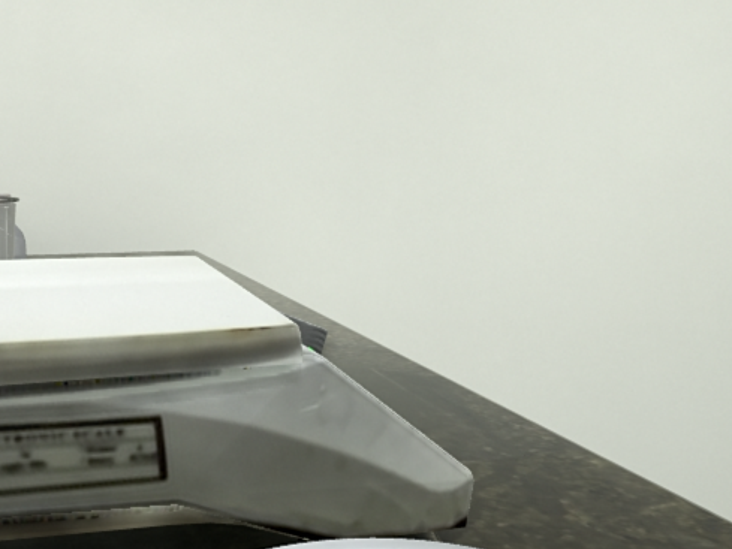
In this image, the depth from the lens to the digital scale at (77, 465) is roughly 30 cm.
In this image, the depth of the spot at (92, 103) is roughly 174 cm.
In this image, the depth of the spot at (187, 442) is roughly 31 cm.
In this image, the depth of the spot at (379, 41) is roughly 194 cm.
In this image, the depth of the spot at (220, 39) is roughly 182 cm.
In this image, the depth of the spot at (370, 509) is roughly 34 cm.
